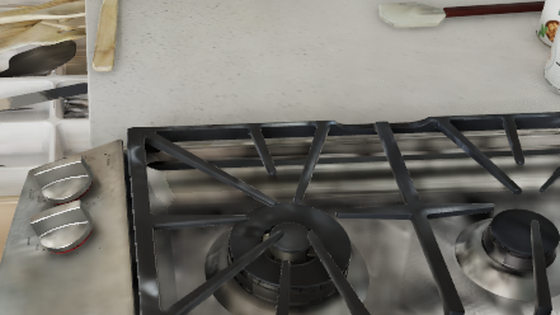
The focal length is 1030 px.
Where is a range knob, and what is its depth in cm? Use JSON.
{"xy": [67, 173], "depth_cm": 100.4}
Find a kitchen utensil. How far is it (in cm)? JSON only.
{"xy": [418, 14], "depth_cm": 128.7}
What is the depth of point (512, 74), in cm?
120.0
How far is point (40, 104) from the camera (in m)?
1.405
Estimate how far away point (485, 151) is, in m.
1.081
